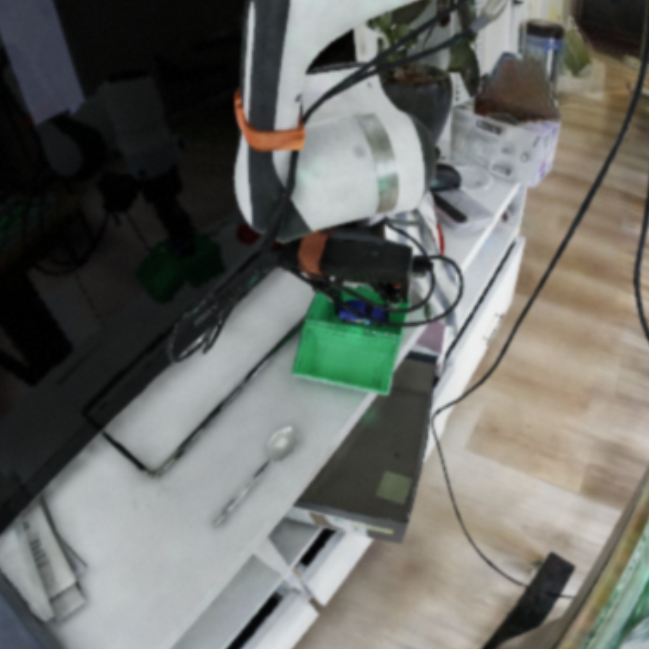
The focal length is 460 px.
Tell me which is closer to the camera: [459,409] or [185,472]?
[185,472]

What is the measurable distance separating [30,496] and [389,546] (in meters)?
0.828

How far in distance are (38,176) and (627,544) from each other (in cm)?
68.2

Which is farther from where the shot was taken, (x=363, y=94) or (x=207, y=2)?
(x=207, y=2)

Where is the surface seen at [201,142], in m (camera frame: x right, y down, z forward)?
(-0.163, -0.237, 0.554)

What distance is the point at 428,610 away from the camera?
35.53 inches

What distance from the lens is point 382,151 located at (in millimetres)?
354

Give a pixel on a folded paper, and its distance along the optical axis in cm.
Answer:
(31, 535), 47.9 cm

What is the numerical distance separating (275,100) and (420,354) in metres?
0.580

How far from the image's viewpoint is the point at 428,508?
1.087m

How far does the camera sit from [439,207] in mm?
880

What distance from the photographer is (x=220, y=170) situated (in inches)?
23.60

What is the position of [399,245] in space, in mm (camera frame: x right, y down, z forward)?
(77, -80, 462)

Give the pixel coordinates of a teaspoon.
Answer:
(289, 437)

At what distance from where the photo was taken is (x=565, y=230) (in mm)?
1836

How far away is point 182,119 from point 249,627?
90.6 centimetres

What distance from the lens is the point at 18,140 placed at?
357 mm

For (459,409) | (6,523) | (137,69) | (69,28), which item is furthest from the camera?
(459,409)

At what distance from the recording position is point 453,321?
70.7 cm
